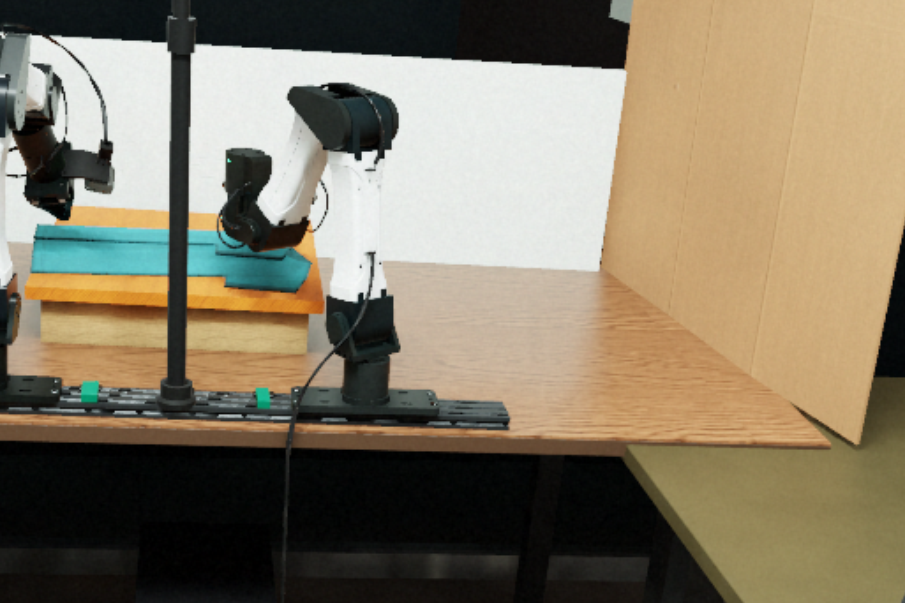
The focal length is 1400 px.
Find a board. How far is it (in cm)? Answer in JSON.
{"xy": [78, 297], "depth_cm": 204.4}
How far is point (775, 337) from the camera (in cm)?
214.6
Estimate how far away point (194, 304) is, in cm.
206.4
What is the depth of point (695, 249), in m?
2.368
